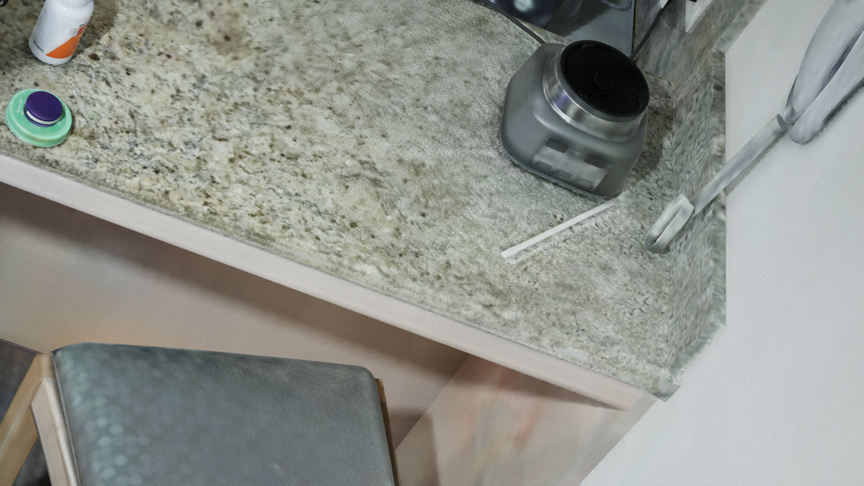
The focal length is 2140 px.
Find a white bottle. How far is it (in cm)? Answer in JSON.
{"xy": [53, 39], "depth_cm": 233.5}
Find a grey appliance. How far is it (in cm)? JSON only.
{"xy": [597, 89], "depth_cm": 256.5}
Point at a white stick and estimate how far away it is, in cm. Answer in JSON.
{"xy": [529, 243], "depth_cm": 251.4}
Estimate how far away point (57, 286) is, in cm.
320.0
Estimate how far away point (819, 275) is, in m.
2.249
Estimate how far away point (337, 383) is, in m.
2.717
